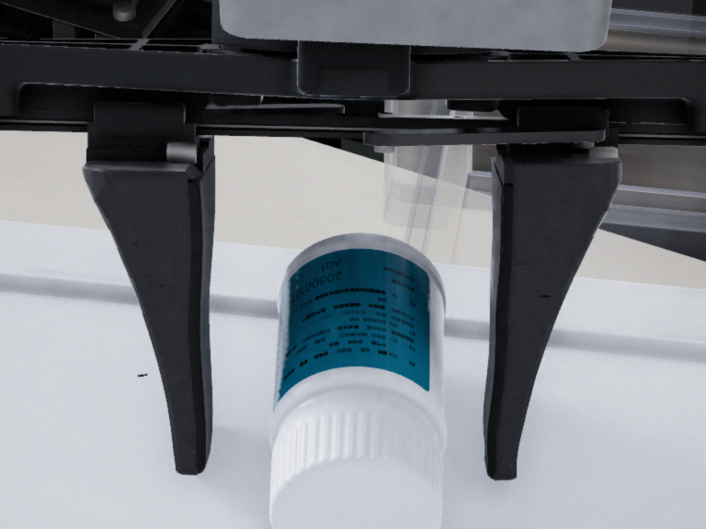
Query: Give me the range from the camera to the spot at 704,435.
a) 0.93m b) 0.60m
Result: b
Query: What's the depth of the white bottle at 391,312 in this frame?
a) 1.06m b) 0.57m c) 0.31m
Result: b
Query: How much distance separates the camera from the spot at 314,144?
a) 1.67m b) 1.05m c) 0.66m
Result: b
Query: Estimate the distance from the camera to the spot at 688,517.
a) 0.58m b) 0.30m
Result: a
